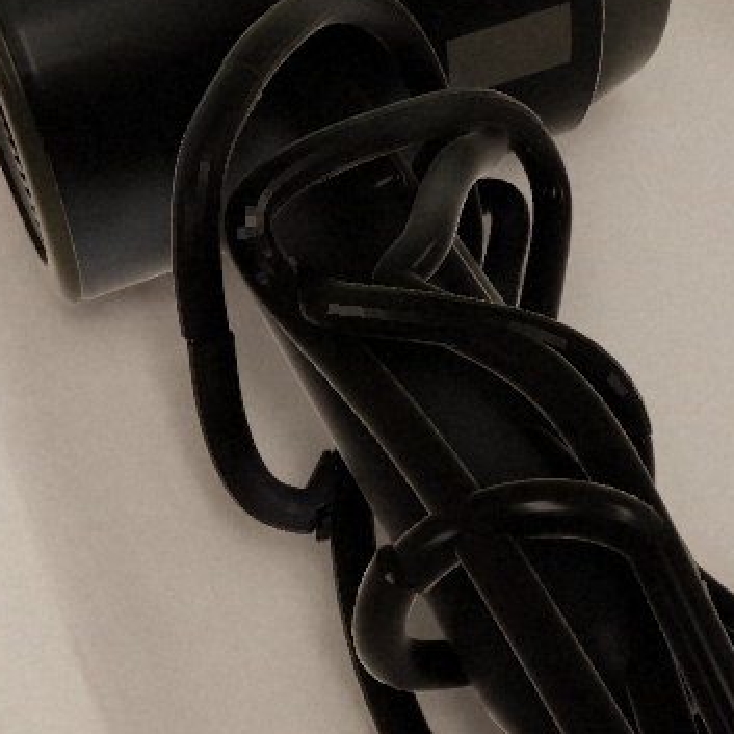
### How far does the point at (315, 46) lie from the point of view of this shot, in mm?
250 mm

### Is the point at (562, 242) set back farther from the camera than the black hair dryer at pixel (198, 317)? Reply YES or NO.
YES

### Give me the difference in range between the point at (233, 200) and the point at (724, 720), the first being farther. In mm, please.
38 mm

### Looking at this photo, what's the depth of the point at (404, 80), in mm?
258 mm

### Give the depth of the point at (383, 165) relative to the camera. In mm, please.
234 mm

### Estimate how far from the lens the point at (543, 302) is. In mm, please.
248 mm

